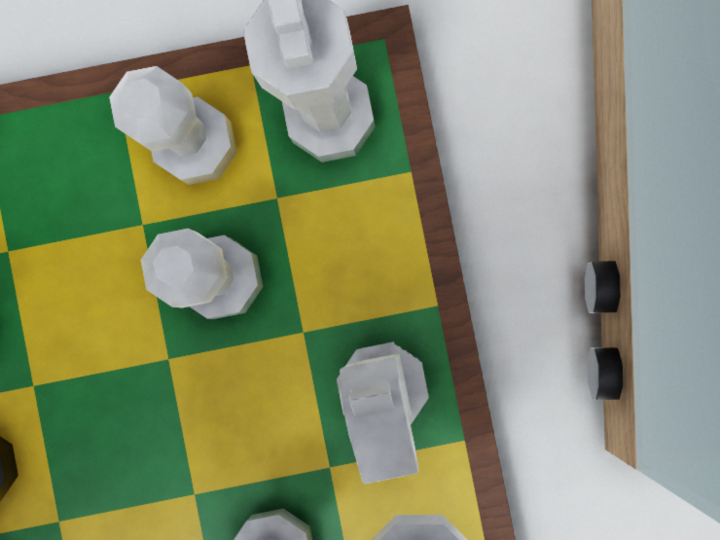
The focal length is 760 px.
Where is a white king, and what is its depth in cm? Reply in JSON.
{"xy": [338, 121], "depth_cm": 18.3}
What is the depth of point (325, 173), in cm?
19.9
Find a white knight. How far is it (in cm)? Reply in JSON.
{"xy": [378, 378], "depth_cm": 15.4}
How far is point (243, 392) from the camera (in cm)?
19.8
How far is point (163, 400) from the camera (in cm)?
19.8
